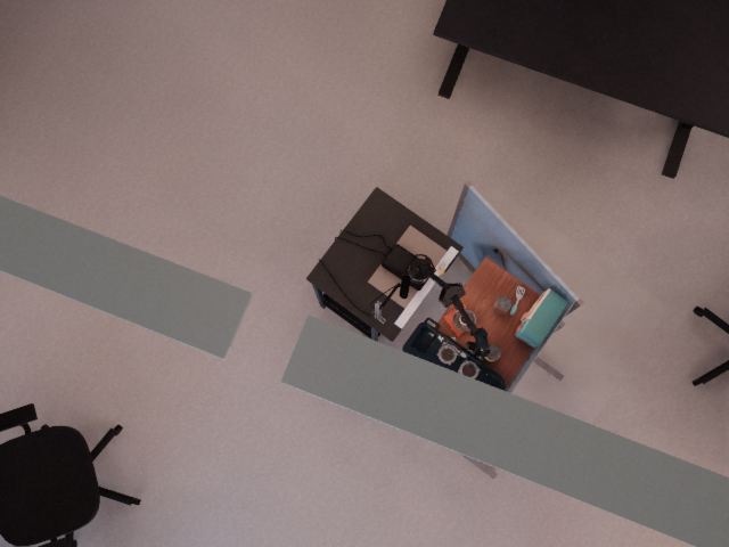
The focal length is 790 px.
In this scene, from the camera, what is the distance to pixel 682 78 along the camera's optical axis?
363.4 centimetres

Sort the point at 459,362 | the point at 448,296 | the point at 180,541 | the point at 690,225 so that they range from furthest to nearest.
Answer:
the point at 690,225 > the point at 180,541 > the point at 459,362 > the point at 448,296

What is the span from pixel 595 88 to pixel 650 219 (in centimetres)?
96.4

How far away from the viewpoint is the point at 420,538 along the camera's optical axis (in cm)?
390.7

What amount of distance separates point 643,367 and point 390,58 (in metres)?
2.179

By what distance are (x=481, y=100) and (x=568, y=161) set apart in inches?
23.29

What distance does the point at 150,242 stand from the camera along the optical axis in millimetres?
4252

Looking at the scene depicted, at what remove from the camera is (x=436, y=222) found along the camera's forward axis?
13.964 feet

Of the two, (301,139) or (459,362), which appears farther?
(301,139)

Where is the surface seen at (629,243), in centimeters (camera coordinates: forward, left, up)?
(421.9, -142.1, 16.2)

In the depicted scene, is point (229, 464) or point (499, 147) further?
point (499, 147)

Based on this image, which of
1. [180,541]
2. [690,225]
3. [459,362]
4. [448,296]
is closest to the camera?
[448,296]

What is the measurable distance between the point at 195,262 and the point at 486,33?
190.4 cm

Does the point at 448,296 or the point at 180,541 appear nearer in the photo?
the point at 448,296

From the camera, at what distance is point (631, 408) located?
403.1cm

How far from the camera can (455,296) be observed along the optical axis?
3121 millimetres

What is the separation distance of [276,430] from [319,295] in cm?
76.9

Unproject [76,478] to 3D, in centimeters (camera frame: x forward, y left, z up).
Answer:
(352.3, 128.8, -91.6)

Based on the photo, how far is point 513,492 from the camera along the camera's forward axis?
3.949 metres

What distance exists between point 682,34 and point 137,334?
3.083 meters

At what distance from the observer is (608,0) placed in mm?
3723

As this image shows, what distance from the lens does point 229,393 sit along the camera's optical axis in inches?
160.32

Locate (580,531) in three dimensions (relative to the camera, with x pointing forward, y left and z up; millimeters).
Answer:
(3905, -1072, -1281)
